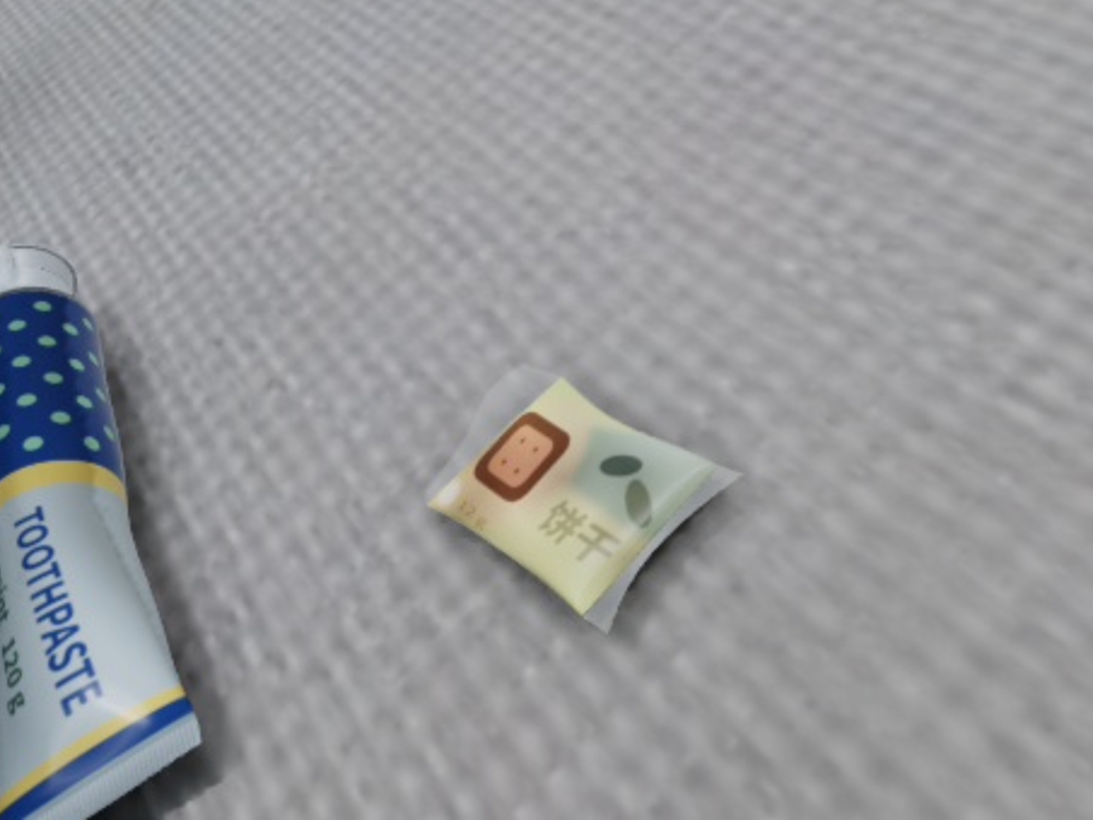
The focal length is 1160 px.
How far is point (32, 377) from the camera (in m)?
0.308
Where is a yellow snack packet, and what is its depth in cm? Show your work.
Position in the image: (597, 534)
Edge pixels: (520, 564), (622, 423)
Size in the image = √((622 - 520)² + (564 - 423)²) = 174 px
Actual size ≈ 3.8 cm
Distance = focal length · actual size / size in the image = 1160 · 3.8 / 174 = 25.3 cm
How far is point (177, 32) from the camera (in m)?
0.502
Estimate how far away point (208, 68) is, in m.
0.467
